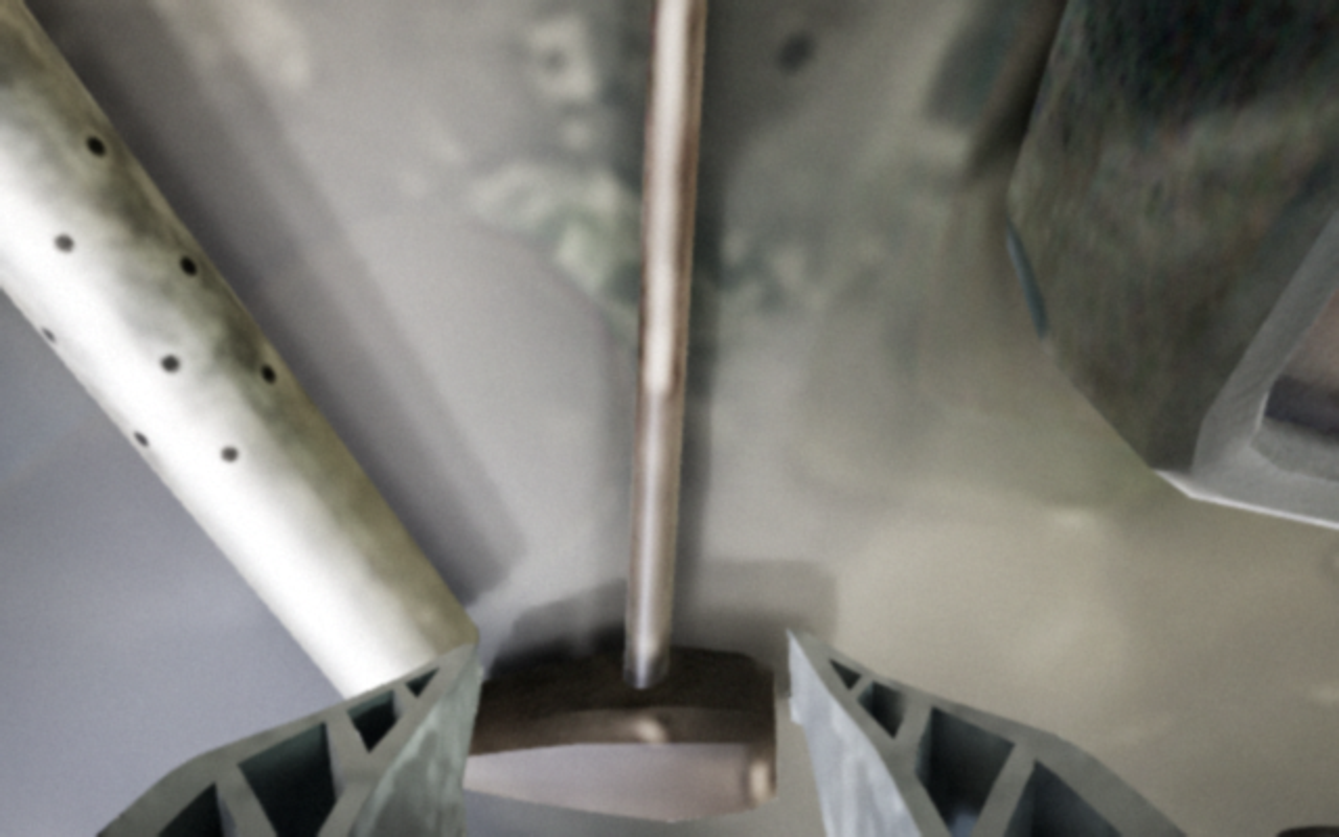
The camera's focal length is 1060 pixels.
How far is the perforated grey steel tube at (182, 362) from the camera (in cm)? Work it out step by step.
Real size ≈ 2.3 cm
Endpoints: (110, 416), (250, 314)
Apparent size = √((250 − 110)² + (416 − 314)²) = 173 px
Distance from the camera = focal length × real size ÷ apparent size = 1060 × 2.3 ÷ 173 = 14.1 cm
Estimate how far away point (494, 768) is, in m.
0.173
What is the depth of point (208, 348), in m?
0.140
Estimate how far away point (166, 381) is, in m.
0.138
